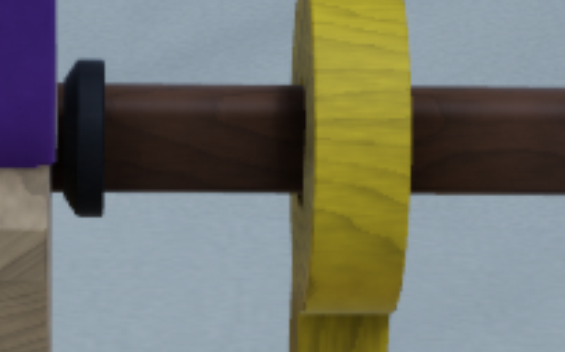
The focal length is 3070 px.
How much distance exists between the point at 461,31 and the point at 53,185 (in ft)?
1.658

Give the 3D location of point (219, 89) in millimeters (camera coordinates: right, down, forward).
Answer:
(-10, -13, 462)

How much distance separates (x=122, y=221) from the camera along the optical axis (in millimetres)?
820

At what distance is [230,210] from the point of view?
2.720 ft

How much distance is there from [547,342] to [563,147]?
31.0 cm

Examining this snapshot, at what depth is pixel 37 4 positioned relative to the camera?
0.416 metres

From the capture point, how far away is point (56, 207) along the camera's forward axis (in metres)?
0.825

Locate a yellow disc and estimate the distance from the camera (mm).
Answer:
(354, 72), 443 mm

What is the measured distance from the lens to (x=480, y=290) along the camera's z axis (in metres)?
0.793

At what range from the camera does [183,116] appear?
45.8 centimetres

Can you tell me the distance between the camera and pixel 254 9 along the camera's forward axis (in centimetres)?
97.0

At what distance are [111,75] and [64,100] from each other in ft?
1.500

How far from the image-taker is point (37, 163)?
0.426 m

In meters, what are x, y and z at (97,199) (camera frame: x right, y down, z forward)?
(-0.028, 0.003, 0.457)
